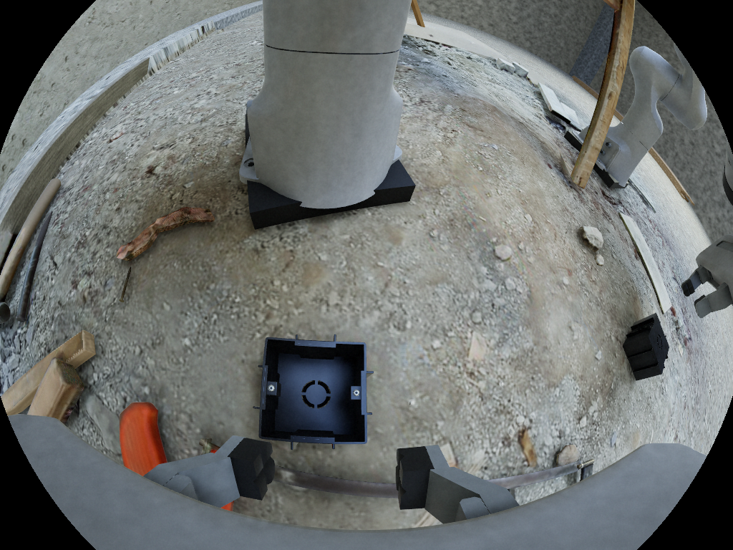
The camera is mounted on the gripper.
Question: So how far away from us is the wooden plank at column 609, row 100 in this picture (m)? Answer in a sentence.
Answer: Relative to the camera, the wooden plank at column 609, row 100 sits at a depth of 0.226 m.

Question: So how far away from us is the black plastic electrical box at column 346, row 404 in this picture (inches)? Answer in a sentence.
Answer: Looking through the camera, the black plastic electrical box at column 346, row 404 is about 7.2 in away.

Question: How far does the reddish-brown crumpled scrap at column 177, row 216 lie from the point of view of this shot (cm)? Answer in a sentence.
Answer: The camera is separated from the reddish-brown crumpled scrap at column 177, row 216 by 22.8 cm.

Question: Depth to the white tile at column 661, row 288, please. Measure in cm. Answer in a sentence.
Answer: Looking through the camera, the white tile at column 661, row 288 is about 31.9 cm away.

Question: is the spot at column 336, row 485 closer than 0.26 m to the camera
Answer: yes

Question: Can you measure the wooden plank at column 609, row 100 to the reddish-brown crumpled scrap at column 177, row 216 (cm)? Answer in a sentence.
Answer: As the crow flies, the wooden plank at column 609, row 100 to the reddish-brown crumpled scrap at column 177, row 216 is 62.2 cm.

